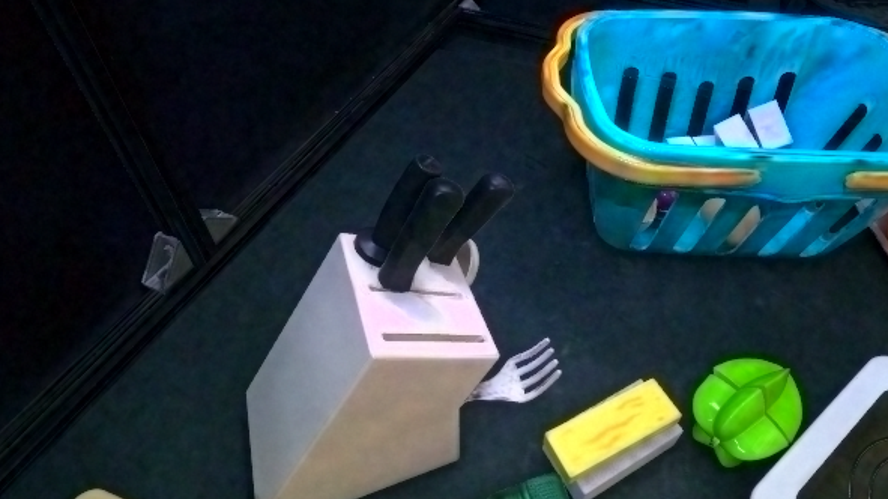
Can you tell how far the yellow block at pixel <604, 436> is from the camera?
=> 0.296 metres.
Estimate the actual length of the yellow block at pixel <604, 436>.
=> 0.077 metres.
Length of the straight line joining the yellow block at pixel <604, 436> and the green toy food at pixel <735, 415>?
=> 0.071 metres.
